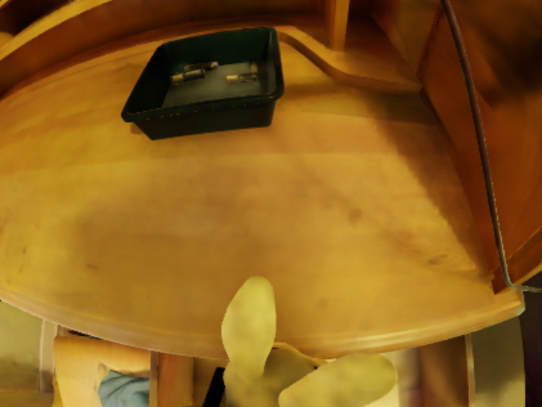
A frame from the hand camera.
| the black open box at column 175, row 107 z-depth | 22.7 cm |
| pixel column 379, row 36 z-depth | 35.1 cm |
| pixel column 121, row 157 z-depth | 27.2 cm |
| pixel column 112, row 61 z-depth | 41.6 cm |
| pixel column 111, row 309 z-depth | 18.8 cm |
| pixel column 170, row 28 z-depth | 41.7 cm |
